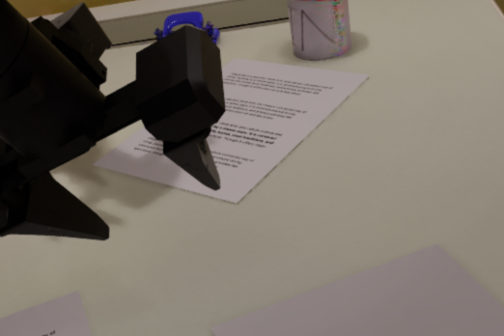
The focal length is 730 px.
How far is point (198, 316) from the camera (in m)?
0.615
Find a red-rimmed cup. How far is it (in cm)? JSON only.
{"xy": [309, 18], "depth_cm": 94.9}
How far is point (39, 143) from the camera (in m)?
0.391
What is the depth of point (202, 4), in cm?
124.9
